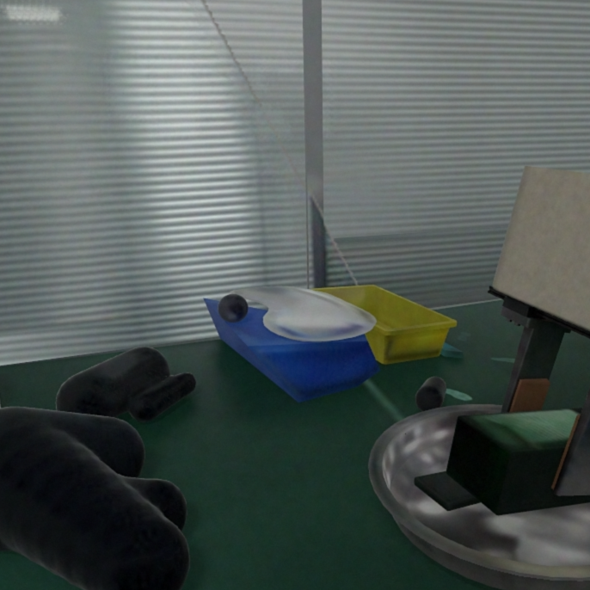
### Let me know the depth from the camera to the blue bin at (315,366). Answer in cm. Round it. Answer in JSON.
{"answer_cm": 57}

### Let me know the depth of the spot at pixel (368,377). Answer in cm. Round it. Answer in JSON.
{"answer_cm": 61}

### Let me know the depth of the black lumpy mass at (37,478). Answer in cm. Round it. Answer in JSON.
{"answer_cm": 34}

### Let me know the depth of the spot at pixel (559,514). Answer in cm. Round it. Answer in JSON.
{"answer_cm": 38}

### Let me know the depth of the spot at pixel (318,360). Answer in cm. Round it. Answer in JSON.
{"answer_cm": 57}

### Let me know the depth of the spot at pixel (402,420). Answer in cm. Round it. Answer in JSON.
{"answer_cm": 45}

